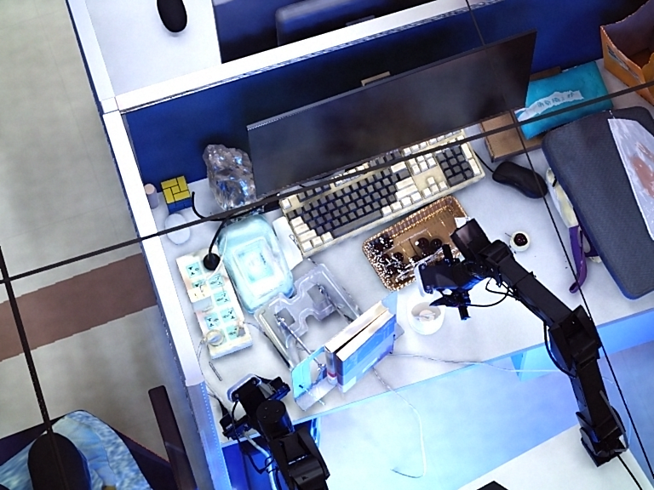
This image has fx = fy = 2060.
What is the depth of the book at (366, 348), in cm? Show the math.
True size ~ 17.9 cm
Endpoints: (337, 379), (394, 319)
Apparent size = sqrt((394 - 337)**2 + (379 - 319)**2) = 83 px
Distance from the camera = focal length * true size / apparent size = 2060 * 17.9 / 83 = 444.3 cm
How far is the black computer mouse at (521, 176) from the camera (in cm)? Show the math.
True size ~ 5.5 cm
Endpoints: (515, 190), (526, 167)
Apparent size = sqrt((526 - 515)**2 + (190 - 167)**2) = 25 px
Distance from the camera = focal length * true size / apparent size = 2060 * 5.5 / 25 = 453.2 cm
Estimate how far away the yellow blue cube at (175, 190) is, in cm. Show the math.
True size ~ 7.4 cm
Endpoints: (172, 179), (181, 210)
Apparent size = sqrt((181 - 172)**2 + (210 - 179)**2) = 32 px
Distance from the camera = focal length * true size / apparent size = 2060 * 7.4 / 32 = 476.4 cm
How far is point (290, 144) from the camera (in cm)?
416.7
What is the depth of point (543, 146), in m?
4.454
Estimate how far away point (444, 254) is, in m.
4.283
